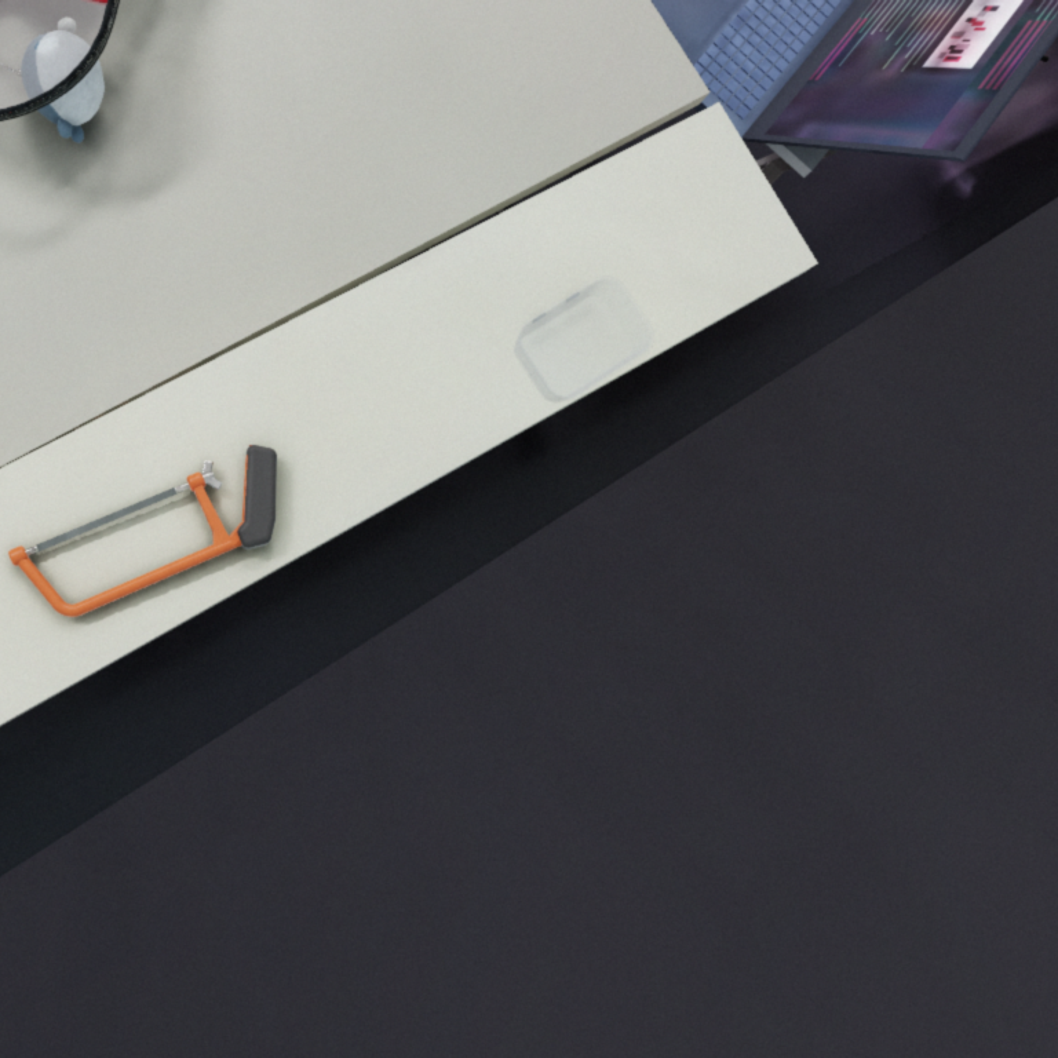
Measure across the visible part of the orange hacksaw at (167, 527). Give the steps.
Real span: about 23.0 cm
Edge pixels: (30, 580), (276, 487)
Span in pixels = sqrt((276 - 30)^2 + (580 - 487)^2) = 263 px
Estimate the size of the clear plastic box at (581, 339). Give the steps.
Real span: about 12.8 cm
Edge pixels: (527, 375), (637, 304)
Span in pixels = sqrt((637 - 527)^2 + (375 - 304)^2) = 131 px
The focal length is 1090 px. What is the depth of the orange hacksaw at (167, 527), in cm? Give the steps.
Distance = focal length * real span / span in pixels = 1090 * 23.0 / 263 = 95.3 cm
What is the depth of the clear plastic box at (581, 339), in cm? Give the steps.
Distance = focal length * real span / span in pixels = 1090 * 12.8 / 131 = 106.5 cm
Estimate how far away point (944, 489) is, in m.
2.001
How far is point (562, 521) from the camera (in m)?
1.860
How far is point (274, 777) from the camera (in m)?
1.710
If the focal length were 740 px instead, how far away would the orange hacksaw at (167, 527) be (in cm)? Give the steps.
Distance = focal length * real span / span in pixels = 740 * 23.0 / 263 = 64.7 cm
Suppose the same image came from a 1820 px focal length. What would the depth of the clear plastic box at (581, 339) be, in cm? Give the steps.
Distance = focal length * real span / span in pixels = 1820 * 12.8 / 131 = 177.8 cm
